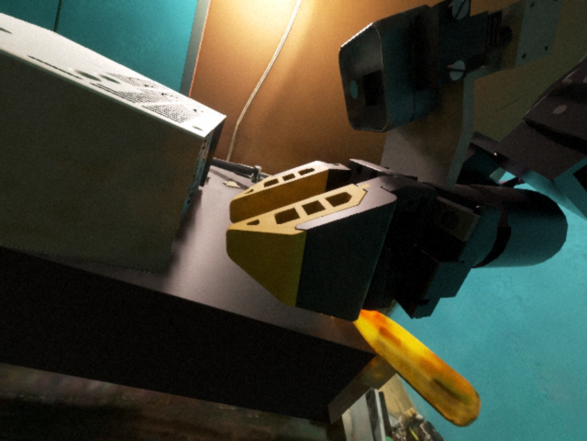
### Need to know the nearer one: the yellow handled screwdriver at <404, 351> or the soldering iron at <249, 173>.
The yellow handled screwdriver, I think.

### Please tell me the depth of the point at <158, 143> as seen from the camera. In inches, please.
3.7 inches or so.

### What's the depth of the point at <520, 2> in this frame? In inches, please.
2.8 inches.

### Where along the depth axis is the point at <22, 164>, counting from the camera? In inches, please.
Somewhere near 3.5 inches.

